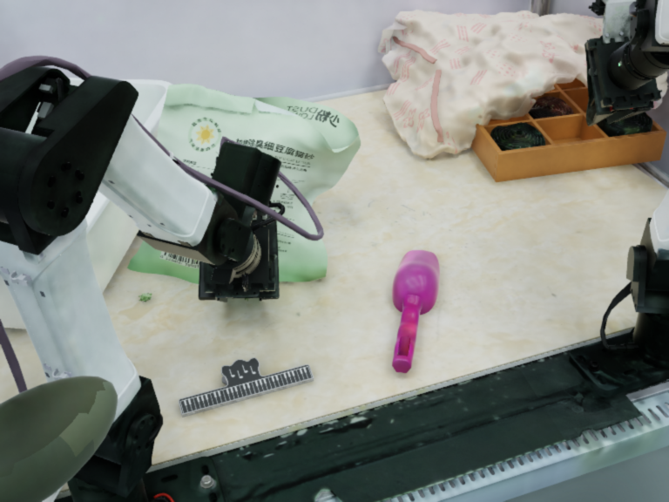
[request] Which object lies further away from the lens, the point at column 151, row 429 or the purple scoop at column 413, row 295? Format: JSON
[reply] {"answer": "purple scoop at column 413, row 295"}
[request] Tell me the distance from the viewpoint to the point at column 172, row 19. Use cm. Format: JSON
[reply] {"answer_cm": 135.4}
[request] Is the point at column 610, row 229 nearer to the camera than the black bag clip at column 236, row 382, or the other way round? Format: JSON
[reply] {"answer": "black bag clip at column 236, row 382"}
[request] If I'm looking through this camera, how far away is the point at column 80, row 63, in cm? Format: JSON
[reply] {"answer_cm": 133.8}
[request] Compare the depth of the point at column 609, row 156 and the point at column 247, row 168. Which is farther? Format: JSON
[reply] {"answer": "point at column 609, row 156"}
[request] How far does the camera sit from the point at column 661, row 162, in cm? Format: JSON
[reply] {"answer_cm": 137.2}
